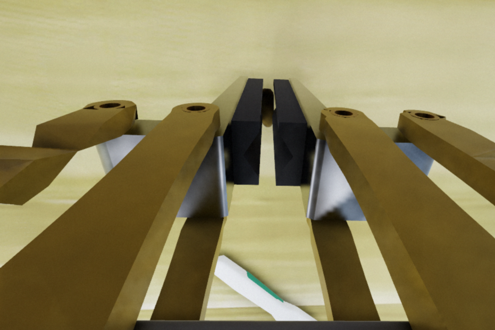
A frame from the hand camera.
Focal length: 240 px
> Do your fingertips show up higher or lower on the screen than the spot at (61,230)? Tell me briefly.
In the frame, the fingertips appear higher than the spot at (61,230).
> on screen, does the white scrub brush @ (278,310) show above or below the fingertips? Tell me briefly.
The white scrub brush @ (278,310) appears below the fingertips in the picture.
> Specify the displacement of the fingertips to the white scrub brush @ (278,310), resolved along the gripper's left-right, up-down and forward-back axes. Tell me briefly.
Approximately 0.3 in right, 7.9 in down and 0.3 in forward.
